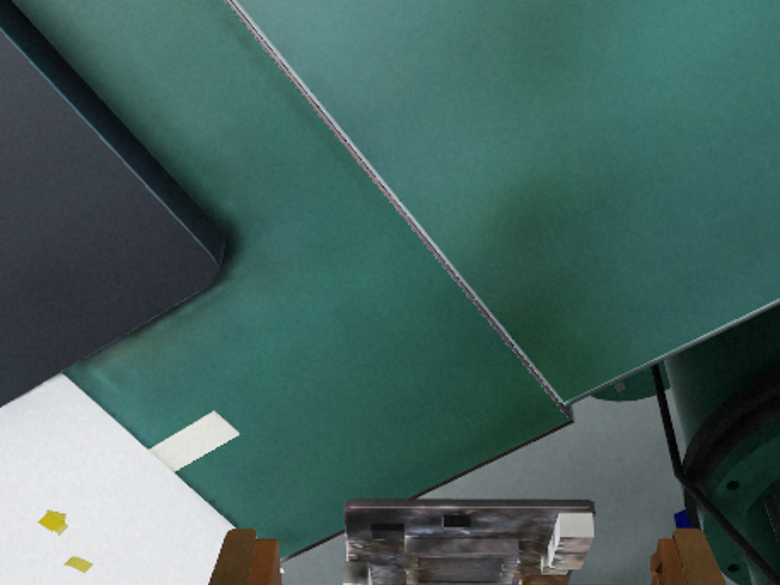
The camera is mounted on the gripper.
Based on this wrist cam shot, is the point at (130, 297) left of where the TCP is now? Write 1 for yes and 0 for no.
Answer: 1
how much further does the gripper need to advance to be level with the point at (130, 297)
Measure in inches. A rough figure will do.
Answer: approximately 8 in
